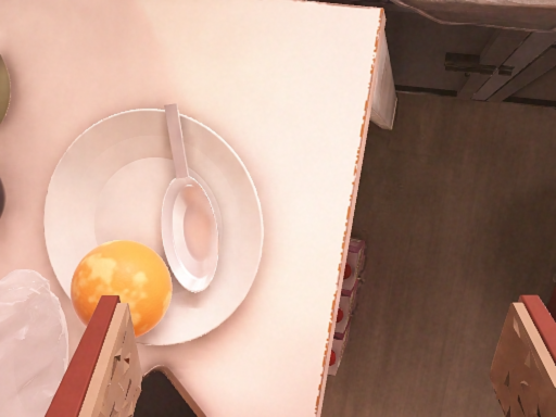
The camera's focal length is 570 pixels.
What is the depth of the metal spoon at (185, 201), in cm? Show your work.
Real size ≈ 15.0 cm
Edge pixels: (173, 103), (197, 292)
Size in the image = √((197 − 173)² + (292 − 103)²) = 191 px
Distance from the camera = focal length × real size ÷ size in the image = 570 × 15.0 ÷ 191 = 44.8 cm
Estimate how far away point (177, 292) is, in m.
0.48
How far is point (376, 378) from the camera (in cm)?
129.1
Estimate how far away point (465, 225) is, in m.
1.22
